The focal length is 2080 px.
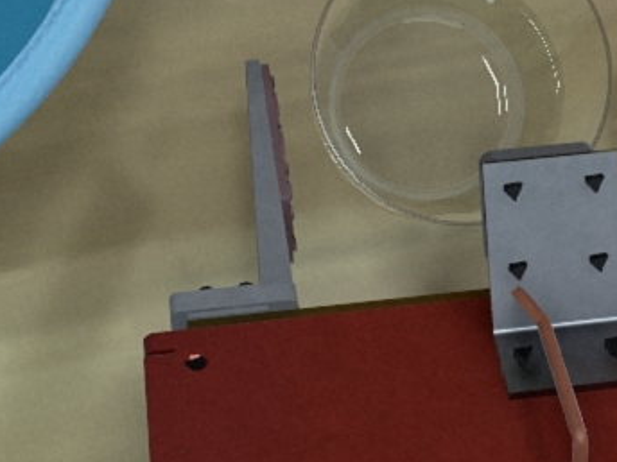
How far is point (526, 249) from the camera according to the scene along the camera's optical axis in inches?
15.86

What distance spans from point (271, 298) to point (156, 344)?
2.7cm

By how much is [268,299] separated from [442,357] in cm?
4.1

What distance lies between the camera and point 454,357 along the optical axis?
1.329 ft

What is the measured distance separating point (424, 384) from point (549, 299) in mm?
30

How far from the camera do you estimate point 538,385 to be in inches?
15.54

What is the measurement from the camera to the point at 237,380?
1.323 ft

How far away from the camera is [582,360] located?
0.400 m

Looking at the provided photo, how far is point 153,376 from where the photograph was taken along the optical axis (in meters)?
0.405

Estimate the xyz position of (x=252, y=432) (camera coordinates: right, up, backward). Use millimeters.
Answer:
(-10, -38, -392)

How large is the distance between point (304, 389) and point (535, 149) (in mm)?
66

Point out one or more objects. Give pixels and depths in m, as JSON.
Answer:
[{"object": "clear glass tumbler", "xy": [465, 9], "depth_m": 0.557}]

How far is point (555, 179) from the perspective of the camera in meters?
0.400

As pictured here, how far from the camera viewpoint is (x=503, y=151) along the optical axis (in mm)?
414

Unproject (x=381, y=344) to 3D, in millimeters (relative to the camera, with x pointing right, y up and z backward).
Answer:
(14, -22, -409)
